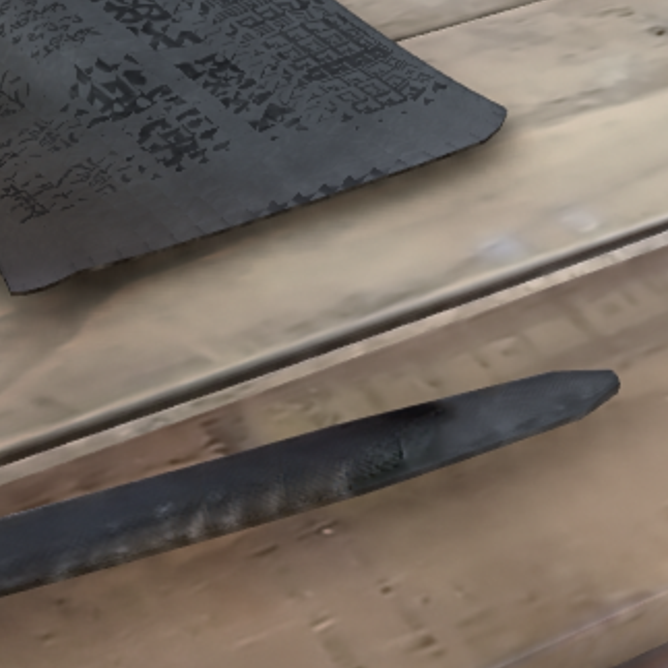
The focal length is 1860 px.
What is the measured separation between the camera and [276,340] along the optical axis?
16.12 inches

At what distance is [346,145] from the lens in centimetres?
46.3

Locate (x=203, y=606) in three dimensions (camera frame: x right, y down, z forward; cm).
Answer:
(-2.3, 4.8, 32.5)

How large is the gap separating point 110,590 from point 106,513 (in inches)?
1.45

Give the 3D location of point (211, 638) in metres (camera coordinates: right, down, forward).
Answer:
(-0.021, 0.053, 0.319)

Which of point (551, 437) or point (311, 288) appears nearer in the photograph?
point (551, 437)

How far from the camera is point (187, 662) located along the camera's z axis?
1.033ft

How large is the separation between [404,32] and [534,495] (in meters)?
0.197

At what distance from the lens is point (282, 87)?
1.587 feet

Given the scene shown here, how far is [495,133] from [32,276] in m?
0.127

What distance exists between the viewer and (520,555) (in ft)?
1.115

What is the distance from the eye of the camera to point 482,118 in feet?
1.543

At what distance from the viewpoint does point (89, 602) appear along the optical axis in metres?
0.323

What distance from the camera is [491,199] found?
0.455 metres

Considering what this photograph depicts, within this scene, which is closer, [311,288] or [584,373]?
[584,373]

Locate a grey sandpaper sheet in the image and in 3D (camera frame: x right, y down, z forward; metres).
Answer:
(135,123), at (-0.049, -0.052, 0.467)

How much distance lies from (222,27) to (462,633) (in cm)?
22.8

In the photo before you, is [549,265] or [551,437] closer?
[551,437]
